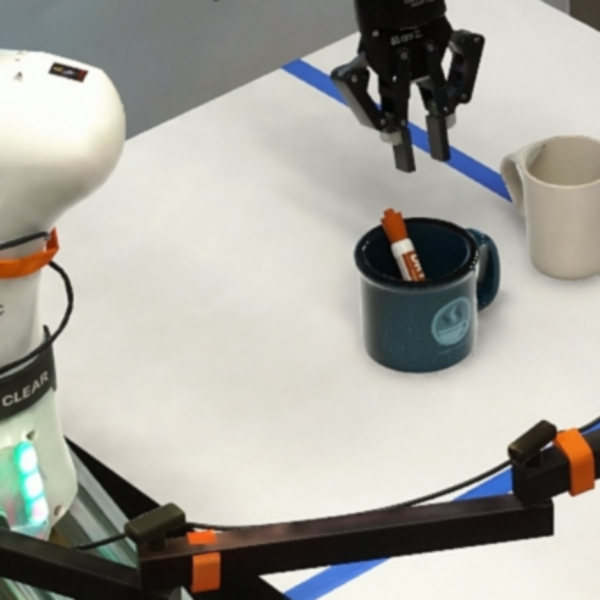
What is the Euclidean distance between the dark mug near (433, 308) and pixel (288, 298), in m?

0.18 metres

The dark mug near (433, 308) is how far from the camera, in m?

3.22 metres

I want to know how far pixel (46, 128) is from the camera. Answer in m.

2.78 metres

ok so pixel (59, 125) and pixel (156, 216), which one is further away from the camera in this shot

pixel (156, 216)

